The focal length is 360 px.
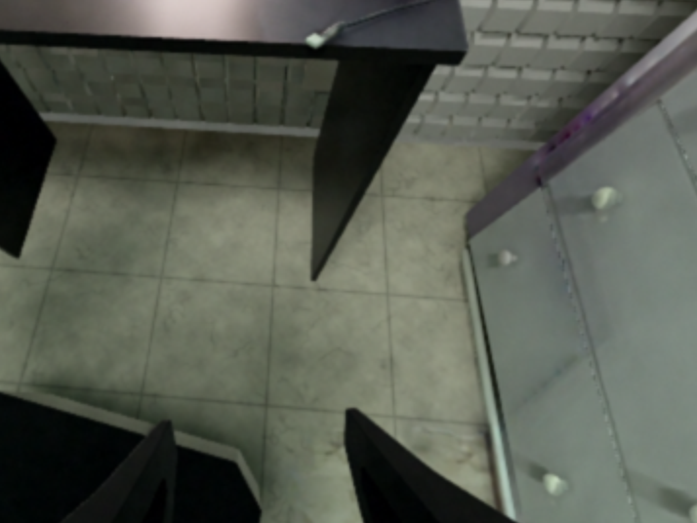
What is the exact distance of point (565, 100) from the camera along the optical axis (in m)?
1.214

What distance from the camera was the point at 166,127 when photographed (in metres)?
1.087

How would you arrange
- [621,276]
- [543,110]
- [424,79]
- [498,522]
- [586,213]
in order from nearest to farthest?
[498,522] → [424,79] → [621,276] → [586,213] → [543,110]

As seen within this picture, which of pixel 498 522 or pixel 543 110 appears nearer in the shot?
pixel 498 522

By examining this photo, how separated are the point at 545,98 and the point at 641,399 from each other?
809 millimetres

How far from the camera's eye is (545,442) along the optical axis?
0.872 m

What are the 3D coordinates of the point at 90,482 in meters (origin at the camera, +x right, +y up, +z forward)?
(-0.457, -0.387, 0.504)

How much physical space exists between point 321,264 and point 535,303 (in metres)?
0.452

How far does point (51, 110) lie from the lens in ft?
2.979

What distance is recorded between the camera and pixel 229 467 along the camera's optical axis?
1.934 ft

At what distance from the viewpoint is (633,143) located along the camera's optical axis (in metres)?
0.751

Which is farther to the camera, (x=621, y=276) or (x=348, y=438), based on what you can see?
(x=621, y=276)

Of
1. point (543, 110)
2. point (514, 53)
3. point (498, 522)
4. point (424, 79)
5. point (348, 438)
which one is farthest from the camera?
point (543, 110)

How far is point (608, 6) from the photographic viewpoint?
0.970 m

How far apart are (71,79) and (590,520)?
1.519m

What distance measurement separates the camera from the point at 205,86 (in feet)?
3.100

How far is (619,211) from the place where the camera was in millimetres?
764

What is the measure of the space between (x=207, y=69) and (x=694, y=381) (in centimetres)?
108.7

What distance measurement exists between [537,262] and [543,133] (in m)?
0.567

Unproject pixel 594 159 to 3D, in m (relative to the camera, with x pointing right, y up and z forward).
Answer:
(0.380, 0.178, 0.813)

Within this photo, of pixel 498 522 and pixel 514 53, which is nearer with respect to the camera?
pixel 498 522

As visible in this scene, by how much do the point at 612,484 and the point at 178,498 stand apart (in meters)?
0.718

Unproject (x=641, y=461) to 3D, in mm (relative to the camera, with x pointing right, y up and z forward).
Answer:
(397, -307, 707)
